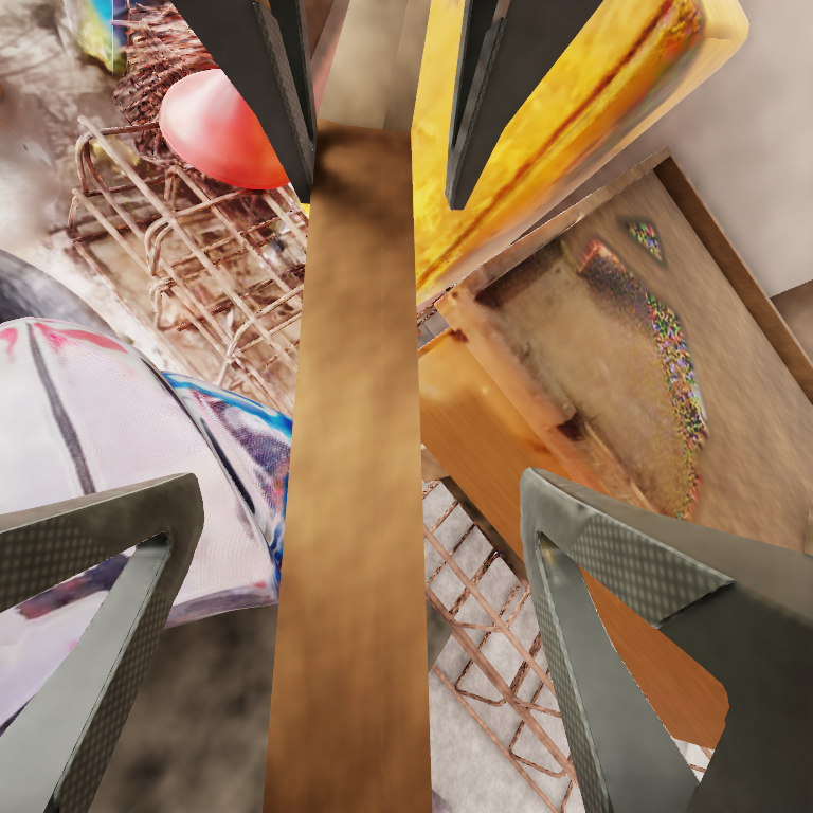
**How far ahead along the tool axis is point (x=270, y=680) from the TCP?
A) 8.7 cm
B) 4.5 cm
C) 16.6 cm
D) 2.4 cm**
C) 16.6 cm

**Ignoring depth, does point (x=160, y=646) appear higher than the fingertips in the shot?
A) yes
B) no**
B) no

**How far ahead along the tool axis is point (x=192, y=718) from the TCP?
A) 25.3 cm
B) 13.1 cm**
B) 13.1 cm

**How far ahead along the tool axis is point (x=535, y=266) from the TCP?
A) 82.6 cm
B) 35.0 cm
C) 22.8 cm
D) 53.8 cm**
C) 22.8 cm

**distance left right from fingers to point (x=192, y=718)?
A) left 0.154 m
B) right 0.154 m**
A) left 0.154 m

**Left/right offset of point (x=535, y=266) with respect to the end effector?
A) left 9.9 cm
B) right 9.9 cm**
B) right 9.9 cm

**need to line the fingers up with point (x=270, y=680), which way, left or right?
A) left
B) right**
A) left

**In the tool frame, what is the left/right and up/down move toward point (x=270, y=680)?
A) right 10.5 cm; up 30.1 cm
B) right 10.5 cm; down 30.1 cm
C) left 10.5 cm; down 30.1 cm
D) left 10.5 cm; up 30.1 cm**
C) left 10.5 cm; down 30.1 cm

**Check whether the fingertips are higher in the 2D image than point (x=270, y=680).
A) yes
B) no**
A) yes

